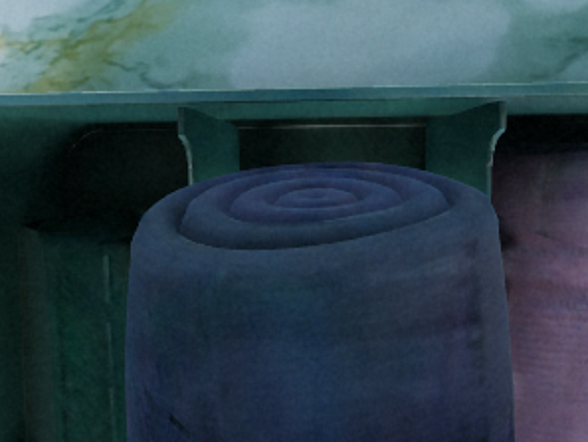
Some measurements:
[INFO] closest to lens, the spot at (325, 36) or the spot at (365, 173): spot at (365, 173)
[INFO] estimated depth of the spot at (147, 26) (centimetres): 18.5
[INFO] the spot at (488, 381) camera distance (centimetres): 7.0
[INFO] the spot at (111, 30) z-depth (centimetres): 18.6
[INFO] the spot at (325, 36) / the spot at (365, 173) distance (centimetres): 10.3
